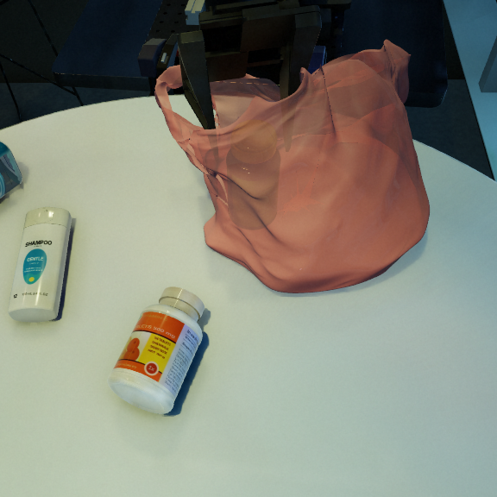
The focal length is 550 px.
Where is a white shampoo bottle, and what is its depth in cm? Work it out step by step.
Position in the image: (32, 291)
Endpoints: (31, 322), (47, 223)
Size in the image = sqrt((47 - 31)**2 + (322 - 223)**2) = 100 px
Physical size ~ 10.1 cm
Depth = focal length * physical size / size in the image = 550 * 10.1 / 100 = 55.5 cm
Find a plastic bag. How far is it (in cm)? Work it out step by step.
Position in the image: (293, 202)
Endpoints: (206, 183), (417, 157)
Size in the image = sqrt((417 - 206)**2 + (183 - 157)**2) = 213 px
Physical size ~ 18.2 cm
Depth = focal length * physical size / size in the image = 550 * 18.2 / 213 = 47.0 cm
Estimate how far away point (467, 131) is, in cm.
208.9
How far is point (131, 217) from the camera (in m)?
0.588
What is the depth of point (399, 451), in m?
0.423
